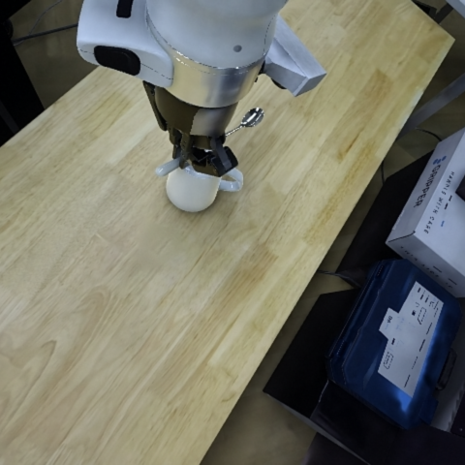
The width of the blue case at x=407, y=360 is 30.8 centimeters.
The picture puts the spoon at x=249, y=118 at a depth of 49.8 centimeters.
The range from the camera to the white carton at x=431, y=243 is 89.2 centimeters.
